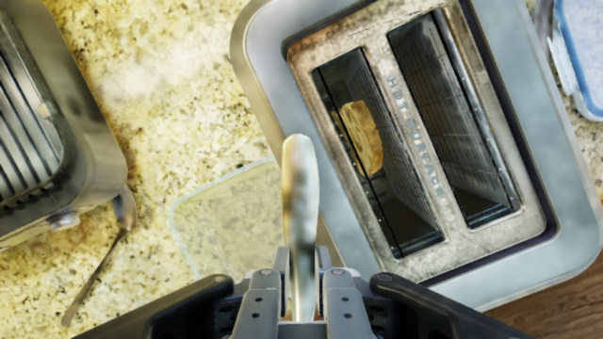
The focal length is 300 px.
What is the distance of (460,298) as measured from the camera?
20.1cm

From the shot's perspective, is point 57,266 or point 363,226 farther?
point 57,266

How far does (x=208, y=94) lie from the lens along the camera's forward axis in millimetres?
391

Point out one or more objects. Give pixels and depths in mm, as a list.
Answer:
- steel spoon (125, 211): 415 mm
- dinner knife (303, 204): 160 mm

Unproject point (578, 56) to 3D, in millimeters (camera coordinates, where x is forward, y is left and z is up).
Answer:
(352, -328, 134)

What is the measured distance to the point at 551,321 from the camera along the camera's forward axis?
1.329 metres

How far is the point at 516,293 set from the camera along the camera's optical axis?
0.650ft

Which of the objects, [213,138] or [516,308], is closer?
[213,138]

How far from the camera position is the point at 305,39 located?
197 mm

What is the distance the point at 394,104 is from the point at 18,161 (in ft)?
1.281

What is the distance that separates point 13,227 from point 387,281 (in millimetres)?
434

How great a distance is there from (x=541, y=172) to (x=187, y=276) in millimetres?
421

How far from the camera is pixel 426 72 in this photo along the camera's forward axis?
0.870ft

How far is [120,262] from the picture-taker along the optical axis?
1.403 ft

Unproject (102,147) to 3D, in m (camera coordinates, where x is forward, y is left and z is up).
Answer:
(0.359, 0.241, 0.027)

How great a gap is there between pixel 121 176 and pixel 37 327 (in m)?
0.292

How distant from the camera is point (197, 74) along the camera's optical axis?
389 millimetres

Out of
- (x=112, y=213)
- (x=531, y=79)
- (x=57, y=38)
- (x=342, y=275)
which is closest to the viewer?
(x=342, y=275)
